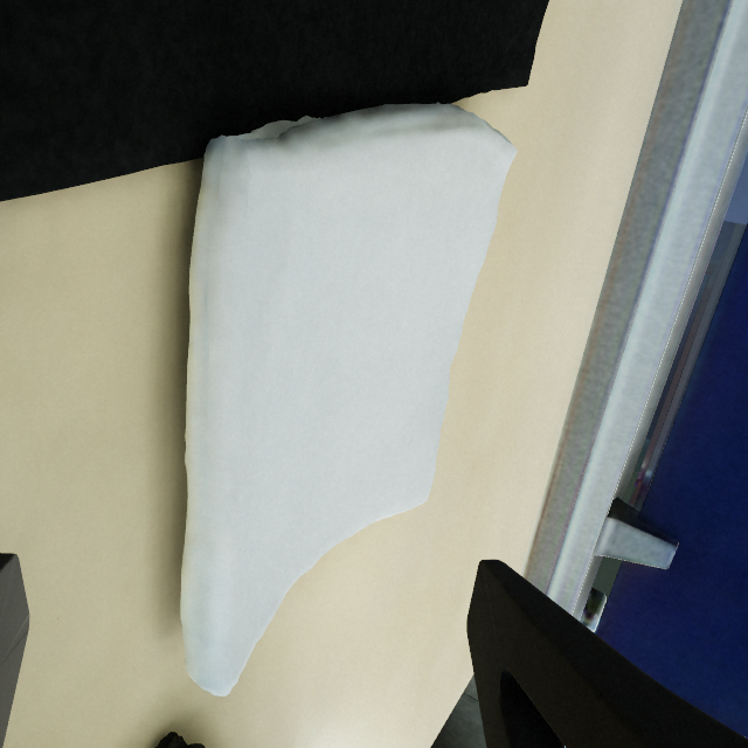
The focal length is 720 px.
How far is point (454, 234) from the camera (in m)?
0.26
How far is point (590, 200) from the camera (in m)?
0.50
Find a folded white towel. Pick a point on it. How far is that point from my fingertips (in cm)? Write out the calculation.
Where the fingertips would meet: at (249, 588), depth: about 10.6 cm
Folded white towel: at (367, 275), depth: about 22.2 cm
Ahead = object depth - fingertip depth = 22.2 - 10.6 = 11.6 cm
Right of the fingertips: about 3.3 cm
Down from the fingertips: about -6.2 cm
Total distance = sqrt(ahead^2 + right^2 + down^2) = sqrt(11.6^2 + 3.3^2 + (-6.2)^2) = 13.6 cm
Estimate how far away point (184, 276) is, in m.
0.17
